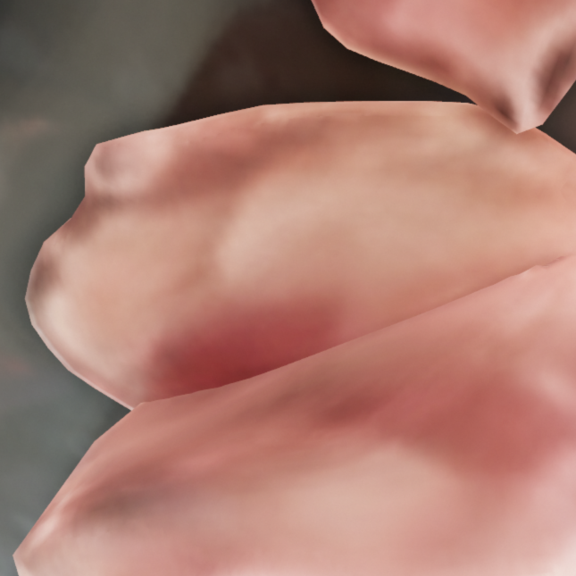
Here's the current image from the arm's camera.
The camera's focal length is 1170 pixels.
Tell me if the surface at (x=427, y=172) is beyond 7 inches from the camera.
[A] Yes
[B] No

B

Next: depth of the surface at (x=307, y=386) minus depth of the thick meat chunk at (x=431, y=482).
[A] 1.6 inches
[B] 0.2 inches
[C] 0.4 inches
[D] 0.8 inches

D

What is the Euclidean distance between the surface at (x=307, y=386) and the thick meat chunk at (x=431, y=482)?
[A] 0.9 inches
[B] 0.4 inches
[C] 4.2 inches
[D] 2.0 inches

A

